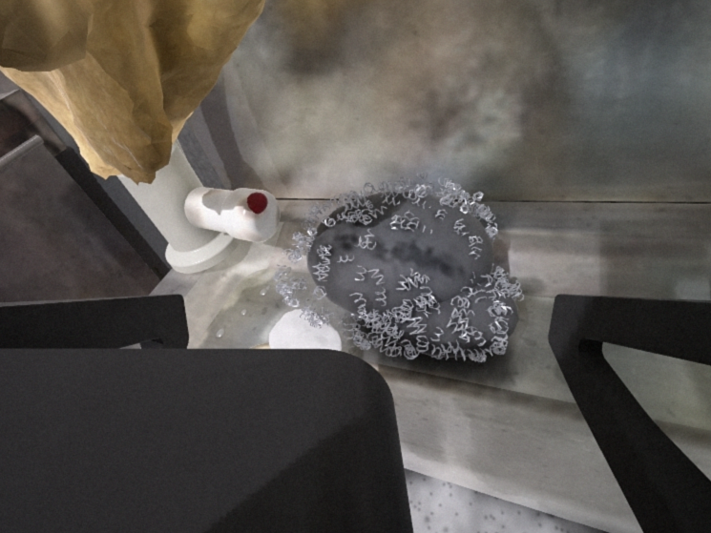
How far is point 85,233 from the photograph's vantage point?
1.307 ft

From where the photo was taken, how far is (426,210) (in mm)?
164

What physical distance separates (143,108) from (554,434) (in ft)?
0.559

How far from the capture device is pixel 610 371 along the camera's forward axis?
97 mm

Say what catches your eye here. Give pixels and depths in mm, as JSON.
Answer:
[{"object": "steel wool scrubber", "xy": [429, 294], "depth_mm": 149}]

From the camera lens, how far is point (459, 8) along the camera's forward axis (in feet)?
0.527

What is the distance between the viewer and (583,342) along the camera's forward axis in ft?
0.329

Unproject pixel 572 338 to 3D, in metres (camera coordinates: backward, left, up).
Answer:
(-0.104, -0.053, -0.018)

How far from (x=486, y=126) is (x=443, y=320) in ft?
0.314

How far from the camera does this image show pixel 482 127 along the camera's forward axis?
7.55 inches

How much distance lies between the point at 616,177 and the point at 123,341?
0.652ft

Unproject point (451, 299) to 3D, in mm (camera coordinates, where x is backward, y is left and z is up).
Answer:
(-155, -36, -12)

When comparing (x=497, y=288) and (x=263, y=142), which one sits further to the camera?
(x=263, y=142)

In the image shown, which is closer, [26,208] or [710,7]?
[710,7]

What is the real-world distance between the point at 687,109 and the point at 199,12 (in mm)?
171

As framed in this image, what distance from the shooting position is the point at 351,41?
0.608 feet

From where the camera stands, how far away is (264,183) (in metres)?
0.274
